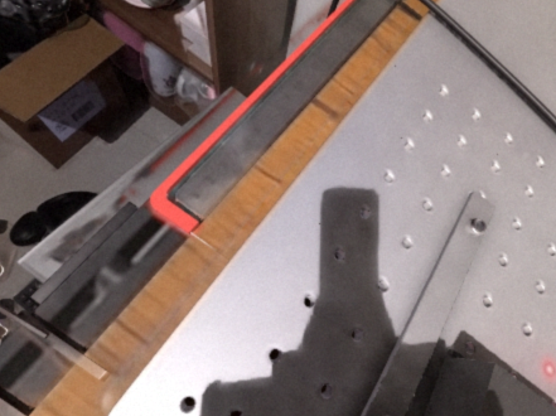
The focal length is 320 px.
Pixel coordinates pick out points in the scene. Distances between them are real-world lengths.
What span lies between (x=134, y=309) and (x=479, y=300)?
0.518 feet

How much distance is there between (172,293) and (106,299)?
0.084ft

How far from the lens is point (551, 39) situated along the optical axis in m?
0.224

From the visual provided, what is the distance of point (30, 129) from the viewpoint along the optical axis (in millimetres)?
837

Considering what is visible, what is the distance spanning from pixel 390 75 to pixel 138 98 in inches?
41.31

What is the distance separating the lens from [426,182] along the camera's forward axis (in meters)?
0.165

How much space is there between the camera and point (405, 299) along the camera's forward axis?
0.142 meters

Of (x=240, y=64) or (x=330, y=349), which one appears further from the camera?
(x=240, y=64)

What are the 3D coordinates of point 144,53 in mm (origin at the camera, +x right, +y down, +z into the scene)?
(-298, -354, 817)

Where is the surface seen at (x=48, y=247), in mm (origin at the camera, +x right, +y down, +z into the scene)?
(-327, 60, 524)

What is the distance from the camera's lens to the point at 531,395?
10.6cm

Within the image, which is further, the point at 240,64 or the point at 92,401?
the point at 240,64

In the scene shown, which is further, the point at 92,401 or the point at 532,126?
the point at 532,126

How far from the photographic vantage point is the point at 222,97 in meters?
0.652

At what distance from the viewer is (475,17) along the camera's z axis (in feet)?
0.715

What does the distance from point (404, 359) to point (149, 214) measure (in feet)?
0.429

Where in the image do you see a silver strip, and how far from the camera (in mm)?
(444,294), 140 mm

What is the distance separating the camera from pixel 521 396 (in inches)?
4.13
